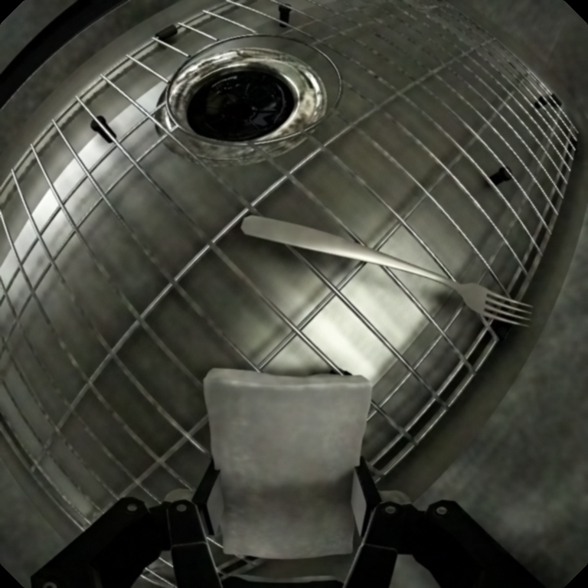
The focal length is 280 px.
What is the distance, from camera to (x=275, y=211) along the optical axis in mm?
159

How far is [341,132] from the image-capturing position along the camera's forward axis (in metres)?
0.141

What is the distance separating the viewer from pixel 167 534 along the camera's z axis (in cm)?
6.4

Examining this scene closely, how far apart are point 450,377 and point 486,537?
9.8 cm

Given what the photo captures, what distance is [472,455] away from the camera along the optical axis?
10.9 cm

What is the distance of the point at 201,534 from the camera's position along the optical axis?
61 mm

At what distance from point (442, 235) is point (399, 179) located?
48mm

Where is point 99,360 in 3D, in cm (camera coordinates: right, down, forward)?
(-13.0, 4.4, 14.8)

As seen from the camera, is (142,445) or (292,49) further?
(292,49)

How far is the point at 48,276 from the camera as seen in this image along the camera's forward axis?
14.9 cm

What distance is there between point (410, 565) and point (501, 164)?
0.835 feet

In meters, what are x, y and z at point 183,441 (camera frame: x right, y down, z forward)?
(-0.059, 0.078, 0.124)

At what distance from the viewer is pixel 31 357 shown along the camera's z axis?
0.144m

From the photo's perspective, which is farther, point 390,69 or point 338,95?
point 390,69

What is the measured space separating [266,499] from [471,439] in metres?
0.115

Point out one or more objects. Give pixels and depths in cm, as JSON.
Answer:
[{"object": "white rectangular block", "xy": [293, 445], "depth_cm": 10.4}, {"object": "fork", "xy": [328, 242], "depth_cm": 12.6}, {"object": "metal sink grid", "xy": [495, 180], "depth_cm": 15.9}]

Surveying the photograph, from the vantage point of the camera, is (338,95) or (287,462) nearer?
(287,462)

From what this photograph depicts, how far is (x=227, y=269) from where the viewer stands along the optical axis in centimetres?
15.4
